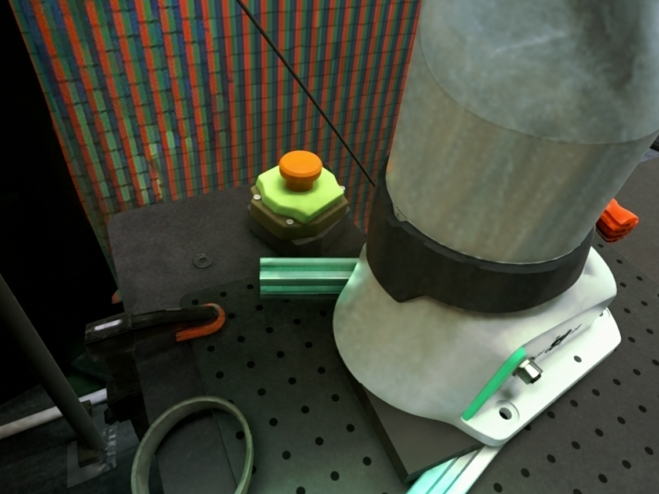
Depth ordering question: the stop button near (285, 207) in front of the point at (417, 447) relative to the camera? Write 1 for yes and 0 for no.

0

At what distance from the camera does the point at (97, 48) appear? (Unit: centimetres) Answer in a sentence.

The estimated depth of the point at (97, 48) from the camera is 80.2 centimeters.

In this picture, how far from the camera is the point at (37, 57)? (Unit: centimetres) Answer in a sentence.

The point at (37, 57) appears at a camera distance of 76.4 centimeters.

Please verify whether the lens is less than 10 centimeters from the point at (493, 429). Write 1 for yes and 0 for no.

0

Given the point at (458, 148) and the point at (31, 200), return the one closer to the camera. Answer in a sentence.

Between the point at (458, 148) and the point at (31, 200), the lens is nearest to the point at (458, 148).

